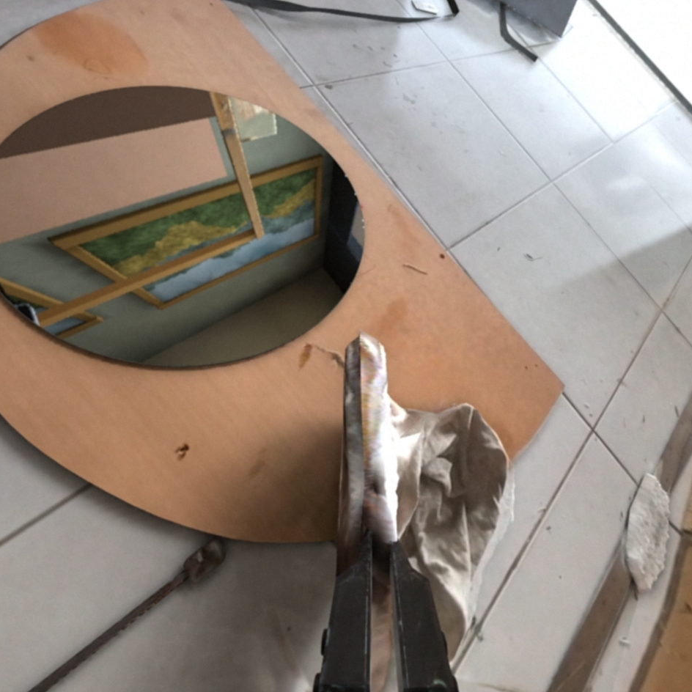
Q1. Which way must you shift to be aligned with the long flat strip at 596,612: left or right? Answer in a sentence.
A1. That's right.

Q2. From the camera, how far is the long flat strip at 596,612? In inches, please. Tell me briefly.
A2. Maybe 9.2 in.

Q3. how do i move the hand so it points straight at the round mirror at 193,262, left/right and up/down
In inches, please. Answer in a sentence.
A3. Translate 6.7 in to the left and 6.8 in up.

Q4. How far is the long flat strip at 596,612 displaced vertically from the end effector's aim, in the end effector frame? In inches, please. Tell me briefly.
A4. Estimate: 7.1 in down.

Q5. how far is the half round wooden board at 166,446 in front of gripper along the direction its pointing
In inches, please. Tell me briefly.
A5. Looks like 2.3 in.

Q6. With 7.9 in more along my pointing direction, would I still be short of the white scrap at 649,562?
A6. Nope.

